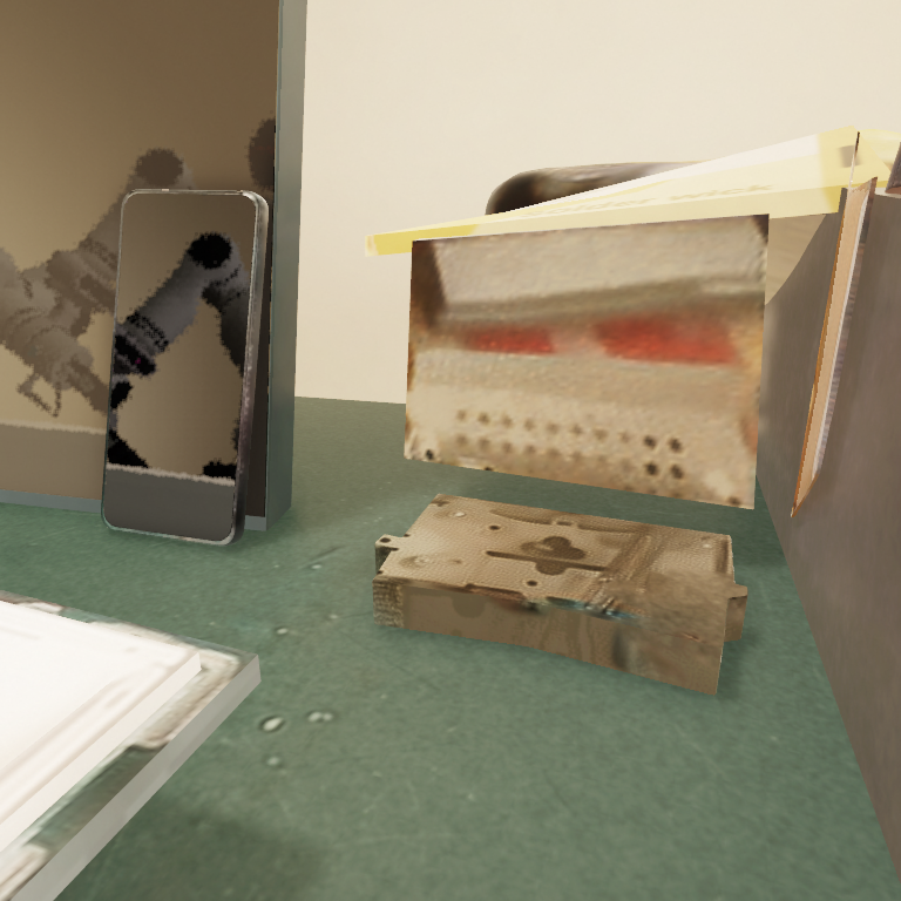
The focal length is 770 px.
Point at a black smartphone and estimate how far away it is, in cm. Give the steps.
Position in the image: (170, 312)
Edges: (171, 539), (196, 190)
Apparent size = sqrt((196 - 171)^2 + (539 - 190)^2) = 350 px
Real size ≈ 15.9 cm
Distance = focal length * real size / apparent size = 770 * 15.9 / 350 = 35.0 cm
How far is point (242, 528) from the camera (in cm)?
34.9
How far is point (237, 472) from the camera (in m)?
0.344
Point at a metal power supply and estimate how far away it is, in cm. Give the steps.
Position in the image: (547, 587)
Edges: (375, 542), (743, 619)
Apparent size = sqrt((743 - 375)^2 + (619 - 542)^2) = 376 px
Real size ≈ 14.3 cm
Distance = focal length * real size / apparent size = 770 * 14.3 / 376 = 29.3 cm
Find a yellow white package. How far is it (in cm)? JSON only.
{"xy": [818, 183], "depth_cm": 30.7}
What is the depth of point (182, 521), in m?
0.351
